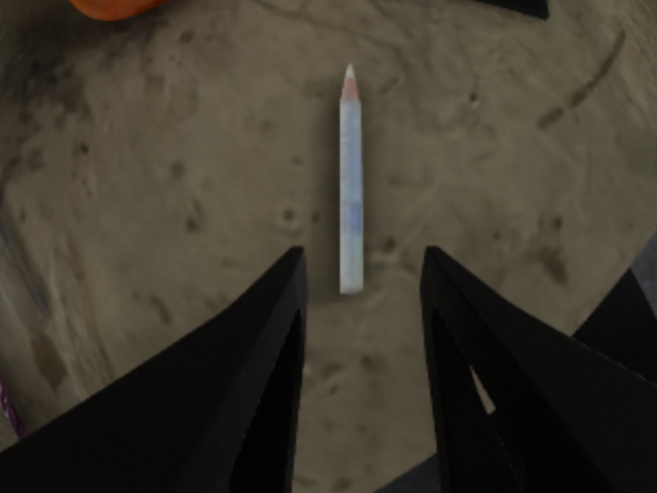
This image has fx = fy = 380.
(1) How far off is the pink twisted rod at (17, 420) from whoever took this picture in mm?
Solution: about 129 mm
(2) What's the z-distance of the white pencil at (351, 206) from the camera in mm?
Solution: about 122 mm
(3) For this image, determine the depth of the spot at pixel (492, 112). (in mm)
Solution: about 130 mm
